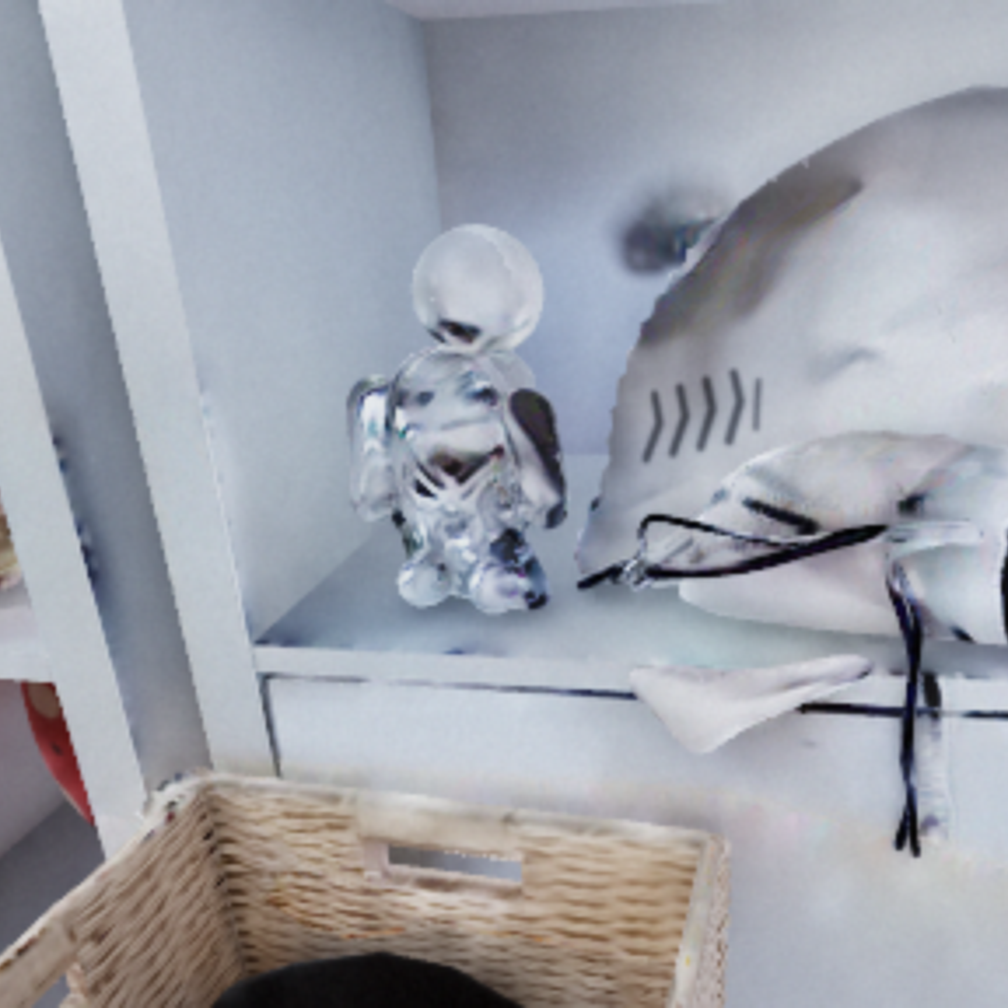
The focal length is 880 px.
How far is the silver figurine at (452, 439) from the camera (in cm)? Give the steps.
Actual span ≈ 18.7 cm
Edges: (431, 242), (470, 597)
Apparent span = sqrt((470 - 431)^2 + (597 - 242)^2) = 357 px
Depth = focal length * actual span / apparent span = 880 * 18.7 / 357 = 46.1 cm
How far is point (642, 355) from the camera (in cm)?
52.6
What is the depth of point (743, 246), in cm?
53.3
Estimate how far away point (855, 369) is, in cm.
48.8
